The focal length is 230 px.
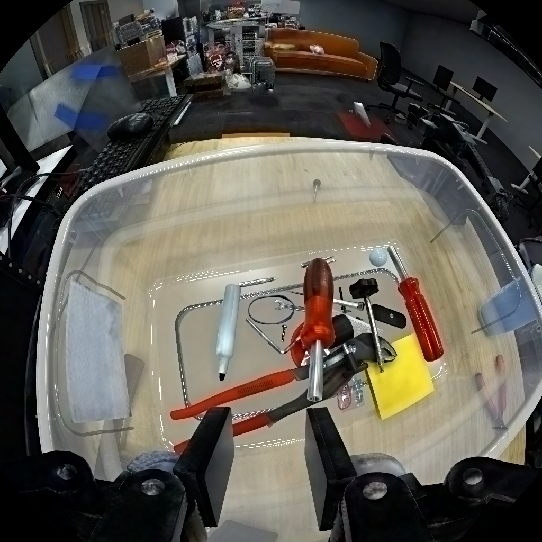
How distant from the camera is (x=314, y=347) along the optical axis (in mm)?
171

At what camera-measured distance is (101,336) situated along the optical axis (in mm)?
145

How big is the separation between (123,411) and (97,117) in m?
0.763

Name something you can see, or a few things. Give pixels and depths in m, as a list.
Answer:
- red-black screwdriver [318, 294]: 0.207 m
- red nut driver [408, 283]: 0.241 m
- mouse [114, 132]: 0.305 m

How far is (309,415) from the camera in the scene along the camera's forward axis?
0.061 m

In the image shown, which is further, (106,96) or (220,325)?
(106,96)

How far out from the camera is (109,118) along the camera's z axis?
0.488 m

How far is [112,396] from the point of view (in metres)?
0.130

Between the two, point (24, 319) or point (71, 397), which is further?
point (24, 319)

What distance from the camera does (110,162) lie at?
11.39 inches

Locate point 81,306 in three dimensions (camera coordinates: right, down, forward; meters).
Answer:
(-0.142, 0.027, 0.131)

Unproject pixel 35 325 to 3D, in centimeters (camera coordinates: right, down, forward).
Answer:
(-22.3, 5.2, 13.4)

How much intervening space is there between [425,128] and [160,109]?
21.95 inches

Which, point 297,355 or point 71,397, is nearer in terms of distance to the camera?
point 71,397

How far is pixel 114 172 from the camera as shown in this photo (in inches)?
10.76

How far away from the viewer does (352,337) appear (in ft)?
0.682

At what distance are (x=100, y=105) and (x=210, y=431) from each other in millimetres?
806

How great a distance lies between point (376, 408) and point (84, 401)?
0.848 feet
